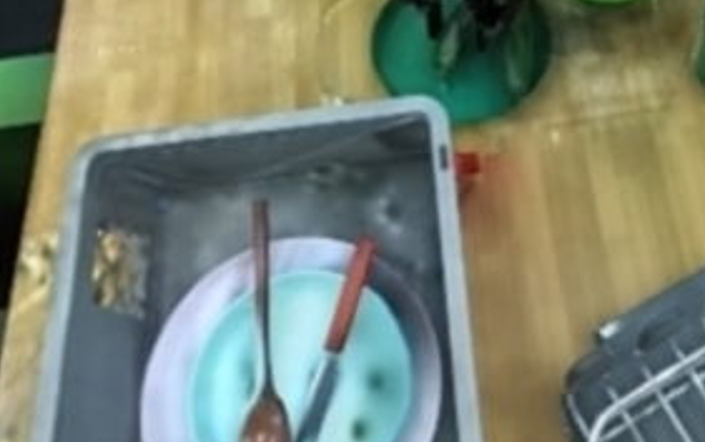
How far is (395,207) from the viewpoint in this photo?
24.07 inches

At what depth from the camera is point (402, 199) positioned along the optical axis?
612 mm

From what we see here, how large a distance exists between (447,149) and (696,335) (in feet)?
0.83

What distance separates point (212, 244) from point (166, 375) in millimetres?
115

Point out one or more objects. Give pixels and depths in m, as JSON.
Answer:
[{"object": "light blue plate", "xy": [294, 297], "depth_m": 0.601}]

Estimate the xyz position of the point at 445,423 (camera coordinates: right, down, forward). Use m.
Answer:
(0.079, 0.162, 0.551)

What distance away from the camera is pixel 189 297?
1.990 ft

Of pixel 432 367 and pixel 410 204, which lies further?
pixel 410 204

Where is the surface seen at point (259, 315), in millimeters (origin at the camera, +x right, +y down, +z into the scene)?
(-72, 75, 582)

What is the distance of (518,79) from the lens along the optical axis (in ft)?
1.93

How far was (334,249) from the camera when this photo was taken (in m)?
0.59

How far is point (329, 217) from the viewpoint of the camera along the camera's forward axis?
0.62 meters

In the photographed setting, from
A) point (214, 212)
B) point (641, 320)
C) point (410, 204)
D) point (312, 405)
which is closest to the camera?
point (641, 320)

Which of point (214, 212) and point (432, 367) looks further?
point (214, 212)

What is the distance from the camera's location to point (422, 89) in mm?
640

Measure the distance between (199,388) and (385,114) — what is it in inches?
10.66

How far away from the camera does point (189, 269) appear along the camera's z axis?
2.095 feet
